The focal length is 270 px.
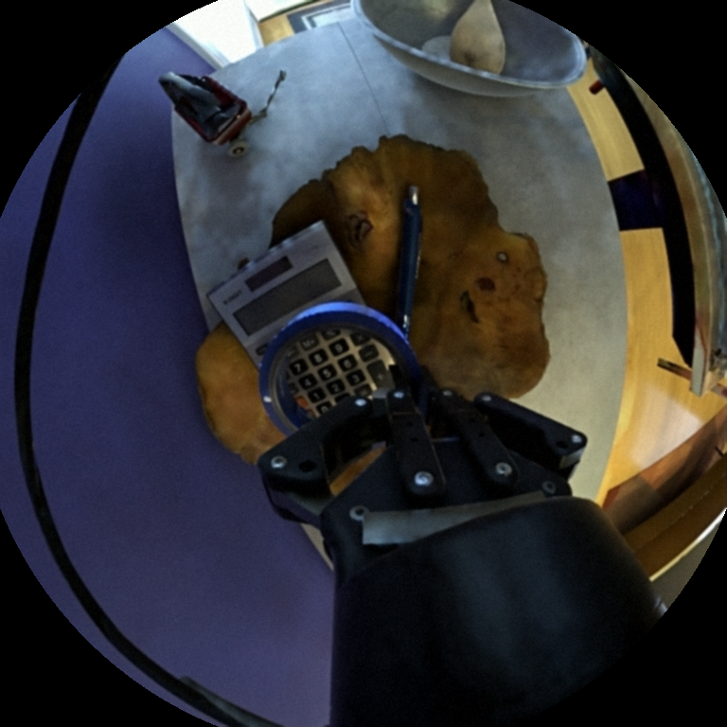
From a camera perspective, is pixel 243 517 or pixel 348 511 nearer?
pixel 348 511

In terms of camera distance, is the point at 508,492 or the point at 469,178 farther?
the point at 469,178

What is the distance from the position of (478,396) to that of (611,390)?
25.3 centimetres

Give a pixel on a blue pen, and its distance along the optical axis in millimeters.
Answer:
[409,279], 182 millimeters

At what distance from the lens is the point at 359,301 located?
18.8cm

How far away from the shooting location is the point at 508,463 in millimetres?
71

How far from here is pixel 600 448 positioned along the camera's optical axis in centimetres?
24.1

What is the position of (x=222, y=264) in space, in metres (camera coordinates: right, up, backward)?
(-0.136, 0.095, -0.224)

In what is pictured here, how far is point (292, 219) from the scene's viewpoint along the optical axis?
0.544 feet

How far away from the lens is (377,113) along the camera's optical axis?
0.541 feet

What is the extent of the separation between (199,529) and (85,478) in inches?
4.70

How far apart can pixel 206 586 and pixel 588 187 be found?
1.721ft

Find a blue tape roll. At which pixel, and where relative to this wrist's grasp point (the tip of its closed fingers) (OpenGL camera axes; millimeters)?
(319, 320), offset (-50, 32, 34)

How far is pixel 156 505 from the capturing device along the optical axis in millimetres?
152

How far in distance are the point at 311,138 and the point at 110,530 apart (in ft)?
1.16

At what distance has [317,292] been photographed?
18.3 centimetres

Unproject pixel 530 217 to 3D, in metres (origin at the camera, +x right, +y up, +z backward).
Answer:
(0.146, 0.128, -0.180)

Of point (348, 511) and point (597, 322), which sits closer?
point (348, 511)

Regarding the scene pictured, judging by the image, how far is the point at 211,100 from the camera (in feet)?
0.35

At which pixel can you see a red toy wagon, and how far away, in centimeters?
(234, 129), 15.2 centimeters
